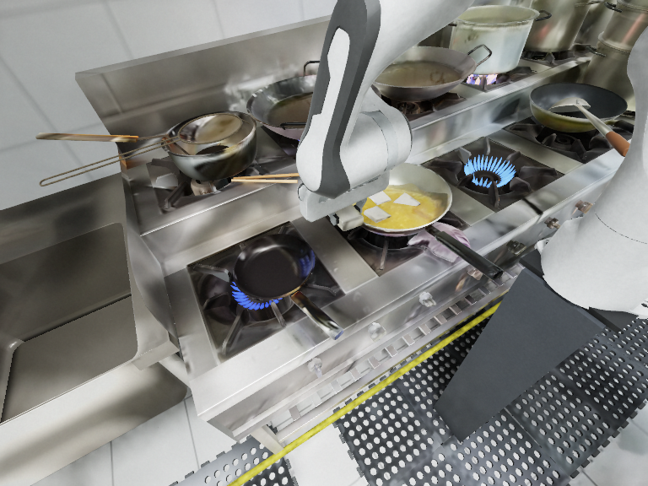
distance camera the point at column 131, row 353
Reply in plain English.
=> 931 millimeters, roughly.
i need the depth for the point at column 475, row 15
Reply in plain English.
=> Roughly 1273 millimeters from the viewpoint.
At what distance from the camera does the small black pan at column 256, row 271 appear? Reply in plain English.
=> Around 738 millimeters.
